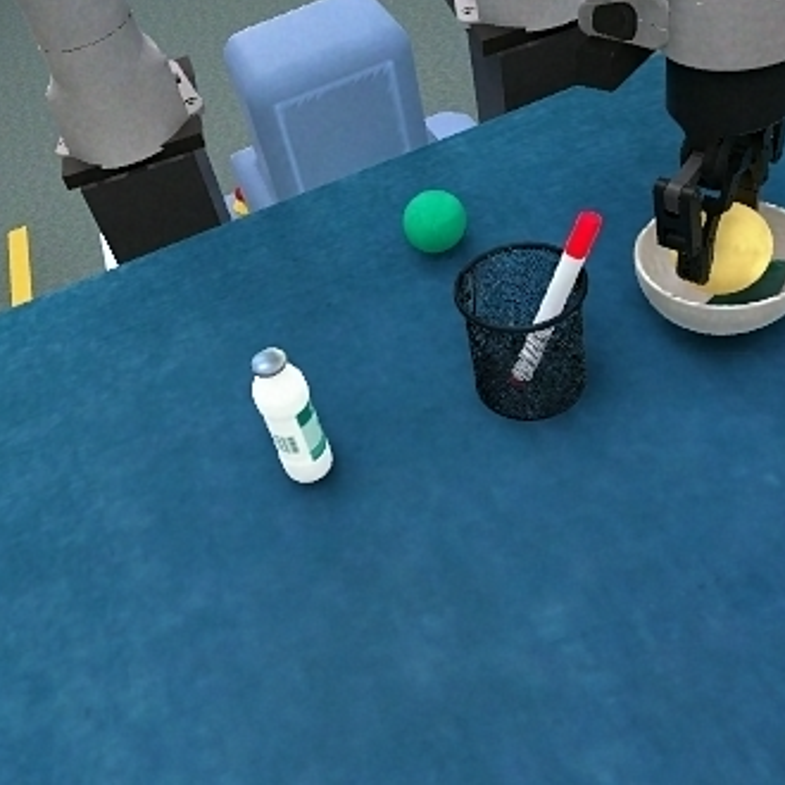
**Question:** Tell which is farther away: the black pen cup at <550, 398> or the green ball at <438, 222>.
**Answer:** The green ball.

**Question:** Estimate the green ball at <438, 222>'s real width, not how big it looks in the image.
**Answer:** About 52 mm.

